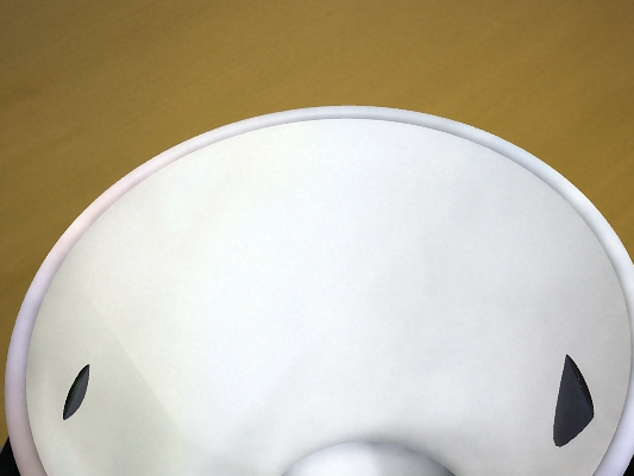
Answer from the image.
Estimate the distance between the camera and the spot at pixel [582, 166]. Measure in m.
Approximately 0.429 meters.

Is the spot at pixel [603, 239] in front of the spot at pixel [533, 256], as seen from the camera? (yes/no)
Yes.

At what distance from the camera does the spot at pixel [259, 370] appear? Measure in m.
Approximately 0.183 meters.

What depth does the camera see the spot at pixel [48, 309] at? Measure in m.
Approximately 0.125 meters.

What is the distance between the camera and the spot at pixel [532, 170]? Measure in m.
Approximately 0.131 meters.

